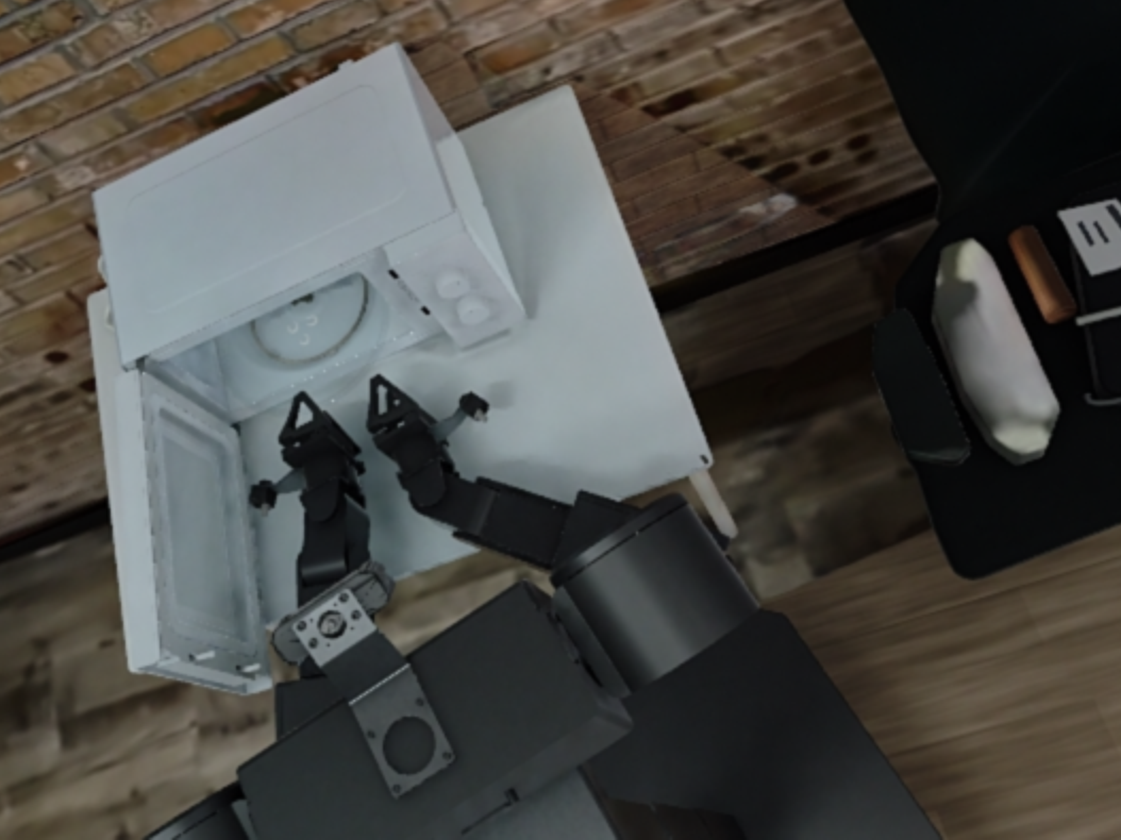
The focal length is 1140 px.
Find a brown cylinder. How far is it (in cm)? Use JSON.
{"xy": [1058, 311], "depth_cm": 152.5}
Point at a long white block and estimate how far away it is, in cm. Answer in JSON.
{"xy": [1013, 428], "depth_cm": 147.8}
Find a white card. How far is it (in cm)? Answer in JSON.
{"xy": [1098, 228], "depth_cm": 153.2}
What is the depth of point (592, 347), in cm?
145.0
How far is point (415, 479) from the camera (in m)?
1.35
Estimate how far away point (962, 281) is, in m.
1.57
